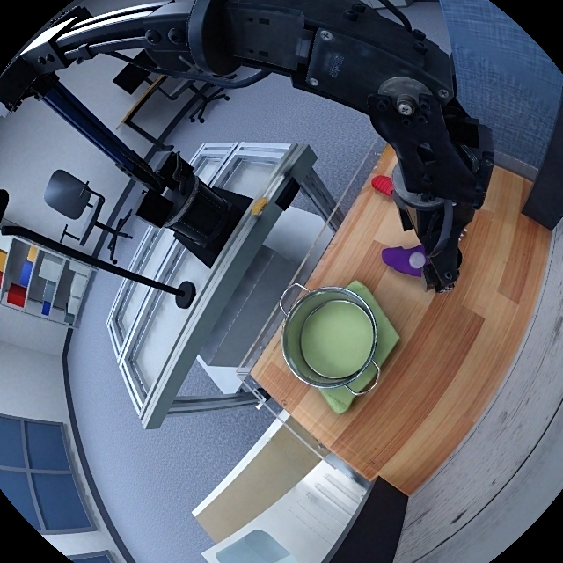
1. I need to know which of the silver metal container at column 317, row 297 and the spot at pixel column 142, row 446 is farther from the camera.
My answer is the spot at pixel column 142, row 446.
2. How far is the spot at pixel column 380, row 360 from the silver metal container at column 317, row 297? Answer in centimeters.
Approximately 8.8 cm.
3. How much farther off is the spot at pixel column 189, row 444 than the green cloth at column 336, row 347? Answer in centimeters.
by 70.9 cm
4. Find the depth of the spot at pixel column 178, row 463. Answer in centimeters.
It's roughly 94.5 cm from the lens.
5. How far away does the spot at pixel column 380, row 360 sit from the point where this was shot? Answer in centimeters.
That's 20.5 cm.
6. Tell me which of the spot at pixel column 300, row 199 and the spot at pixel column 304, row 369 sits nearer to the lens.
The closer one is the spot at pixel column 304, row 369.
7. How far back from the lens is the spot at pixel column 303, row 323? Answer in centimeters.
Roughly 25.8 cm.
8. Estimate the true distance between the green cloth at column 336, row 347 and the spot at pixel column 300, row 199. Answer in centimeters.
Somewhere around 89.8 cm.
